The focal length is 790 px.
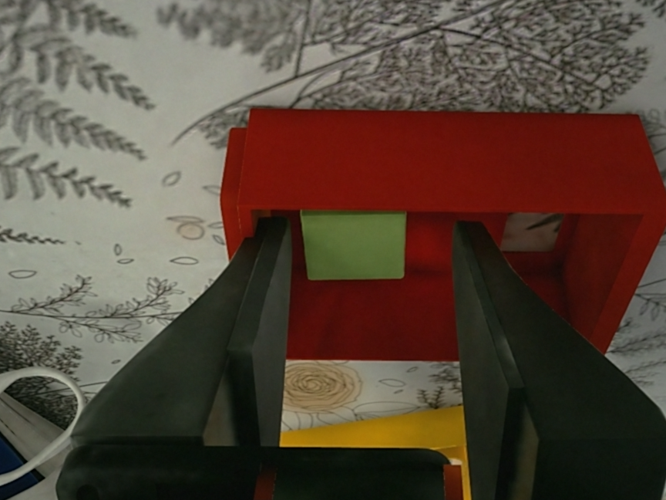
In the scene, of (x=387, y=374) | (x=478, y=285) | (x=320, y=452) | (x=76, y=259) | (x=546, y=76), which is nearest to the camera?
(x=320, y=452)

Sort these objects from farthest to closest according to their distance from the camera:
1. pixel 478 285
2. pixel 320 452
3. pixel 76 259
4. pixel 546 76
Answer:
pixel 76 259
pixel 546 76
pixel 478 285
pixel 320 452

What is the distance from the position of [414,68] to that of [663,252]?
4.11 inches

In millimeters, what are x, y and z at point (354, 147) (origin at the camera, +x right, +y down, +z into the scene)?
(5, -24, 186)

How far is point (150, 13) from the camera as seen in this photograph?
17.7 cm

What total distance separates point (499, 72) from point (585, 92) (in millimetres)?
23

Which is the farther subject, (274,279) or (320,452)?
(274,279)

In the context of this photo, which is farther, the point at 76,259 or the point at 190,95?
the point at 76,259

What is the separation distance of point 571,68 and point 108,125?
4.54 inches

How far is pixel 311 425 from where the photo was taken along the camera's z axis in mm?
323

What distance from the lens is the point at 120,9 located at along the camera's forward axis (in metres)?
0.176

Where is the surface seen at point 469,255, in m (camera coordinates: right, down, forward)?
(0.030, 0.001, 0.176)

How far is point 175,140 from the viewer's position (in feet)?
0.675

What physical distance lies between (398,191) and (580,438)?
72 millimetres

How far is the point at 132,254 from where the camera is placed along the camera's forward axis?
9.51 inches

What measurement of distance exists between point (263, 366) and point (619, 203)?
8.6 cm

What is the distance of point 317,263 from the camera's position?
0.653 ft

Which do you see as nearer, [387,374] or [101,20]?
[101,20]

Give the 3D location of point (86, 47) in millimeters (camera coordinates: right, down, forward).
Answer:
(-57, -47, 184)

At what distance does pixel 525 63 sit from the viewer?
0.607 feet

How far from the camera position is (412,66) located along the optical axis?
0.186m

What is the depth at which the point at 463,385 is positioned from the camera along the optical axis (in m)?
0.184
